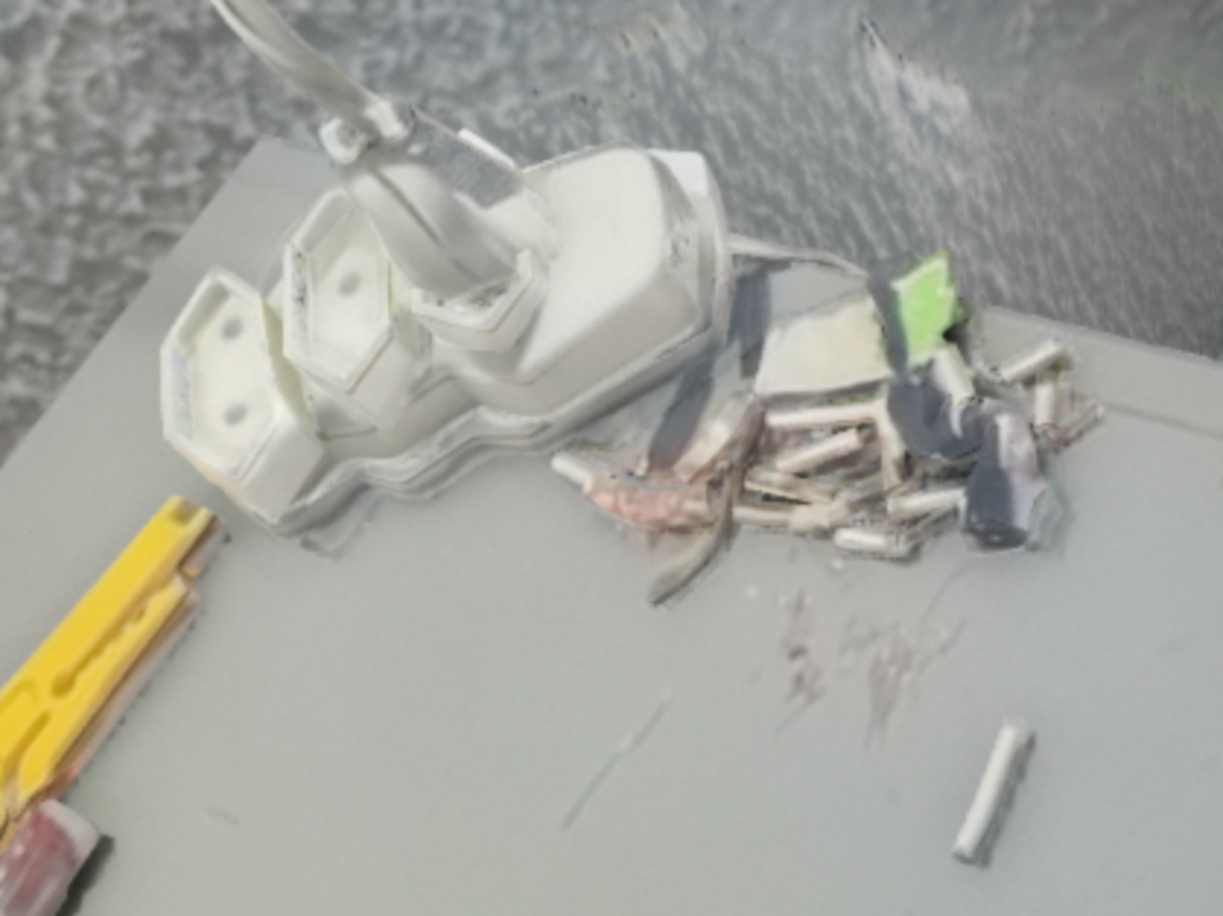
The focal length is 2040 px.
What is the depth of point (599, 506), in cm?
36.5
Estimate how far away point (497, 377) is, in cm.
36.4
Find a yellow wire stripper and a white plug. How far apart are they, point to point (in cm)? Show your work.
Yellow wire stripper: at (51, 695), depth ≈ 38.3 cm
White plug: at (445, 196), depth ≈ 35.1 cm
Difference in the image plane ≈ 11.9 cm
Depth difference = 38.3 - 35.1 = 3.2 cm
Straight-line distance = sqrt(difference in the image plane^2 + depth difference^2) = sqrt(11.9^2 + 3.2^2) = 12.3 cm
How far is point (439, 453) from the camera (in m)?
0.38
